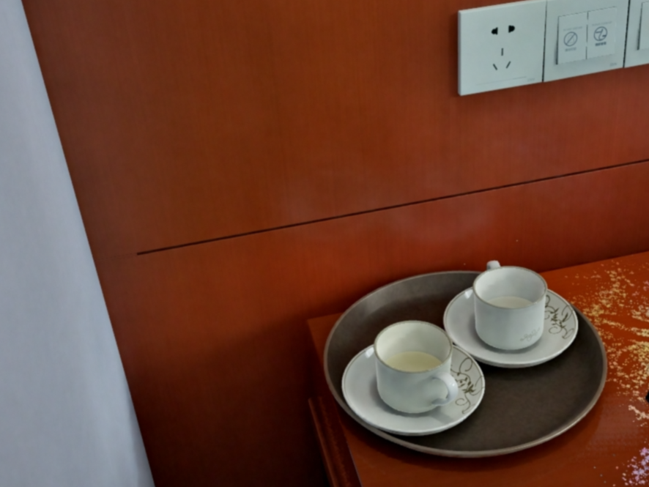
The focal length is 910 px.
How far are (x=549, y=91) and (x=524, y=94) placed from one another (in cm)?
2.7

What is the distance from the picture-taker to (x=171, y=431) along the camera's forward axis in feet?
3.461

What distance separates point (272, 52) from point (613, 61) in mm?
350

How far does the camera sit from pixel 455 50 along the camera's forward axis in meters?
0.879

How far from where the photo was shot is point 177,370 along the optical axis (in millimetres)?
1010

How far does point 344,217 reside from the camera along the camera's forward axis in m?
0.952

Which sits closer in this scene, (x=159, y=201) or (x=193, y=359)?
(x=159, y=201)

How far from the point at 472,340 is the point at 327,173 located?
0.226m

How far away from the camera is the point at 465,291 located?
38.04 inches

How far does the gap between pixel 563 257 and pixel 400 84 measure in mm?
310

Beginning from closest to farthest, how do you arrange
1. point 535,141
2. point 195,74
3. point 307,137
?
point 195,74 < point 307,137 < point 535,141

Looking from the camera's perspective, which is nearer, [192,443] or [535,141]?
[535,141]

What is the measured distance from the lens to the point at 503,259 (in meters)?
1.028

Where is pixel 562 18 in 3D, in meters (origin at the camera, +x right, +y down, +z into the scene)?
(0.231, -0.218, 0.877)

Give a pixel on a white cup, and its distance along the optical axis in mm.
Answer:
(507,299), 938 mm

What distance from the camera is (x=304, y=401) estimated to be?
107.6 centimetres

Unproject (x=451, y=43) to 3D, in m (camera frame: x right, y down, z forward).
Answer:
(0.123, -0.193, 0.874)

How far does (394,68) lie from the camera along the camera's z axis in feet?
2.871
